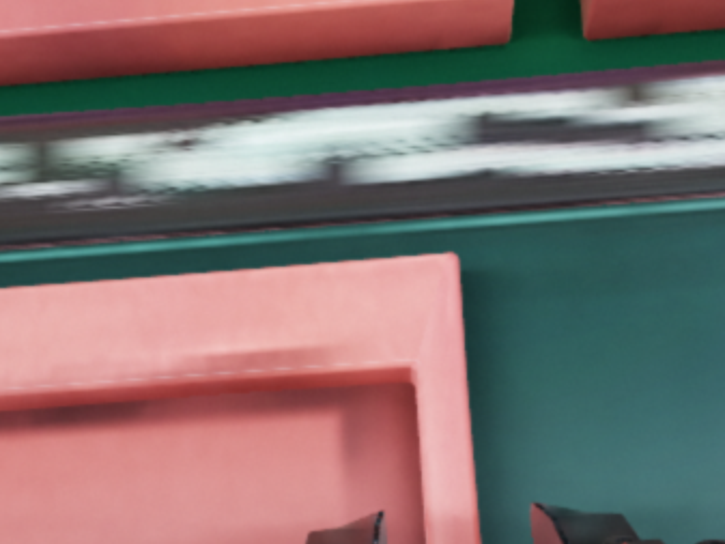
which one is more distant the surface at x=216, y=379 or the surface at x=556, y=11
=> the surface at x=556, y=11
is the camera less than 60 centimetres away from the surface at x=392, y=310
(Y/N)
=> Y
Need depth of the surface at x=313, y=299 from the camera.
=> roughly 28.1 centimetres
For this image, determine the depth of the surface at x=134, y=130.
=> roughly 32.6 centimetres
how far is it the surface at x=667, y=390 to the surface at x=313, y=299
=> roughly 9.7 centimetres
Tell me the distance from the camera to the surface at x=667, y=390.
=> roughly 29.4 centimetres
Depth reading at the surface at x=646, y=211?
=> roughly 30.9 centimetres
